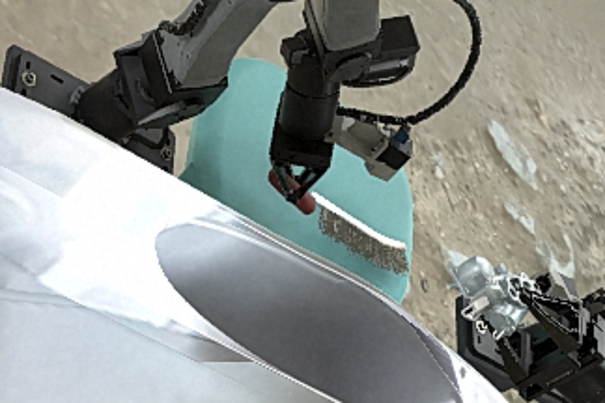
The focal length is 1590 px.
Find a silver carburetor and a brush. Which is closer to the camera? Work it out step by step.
Silver carburetor: at (492, 310), depth ≈ 157.7 cm
Brush: at (346, 232), depth ≈ 177.8 cm
Comparison: 157.7 < 177.8
Answer: silver carburetor
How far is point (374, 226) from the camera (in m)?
1.854
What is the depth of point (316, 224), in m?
1.793
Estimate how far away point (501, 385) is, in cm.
195.9
